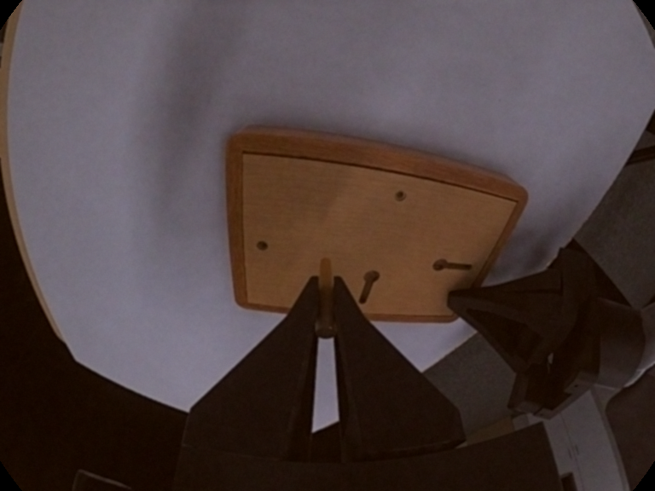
1. What is the depth value of the spot at x=260, y=101?
1. 120 millimetres
2. 237 millimetres
3. 927 millimetres
4. 469 millimetres
1
2. Please determine how far apart the spot at x=350, y=9 and the spot at x=397, y=147 are.
1. 42 millimetres
2. 74 millimetres
2
3. camera to the spot at x=179, y=8 distance pls
1. 42 millimetres
2. 21 millimetres
3. 84 millimetres
4. 166 millimetres
3
4. If you measured from the camera, would the spot at x=620, y=247 or the spot at x=350, y=9 be closer?
1. the spot at x=350, y=9
2. the spot at x=620, y=247
1
5. what is distance of the spot at x=397, y=147 to the camera
1. 128 millimetres
2. 245 millimetres
3. 67 millimetres
1
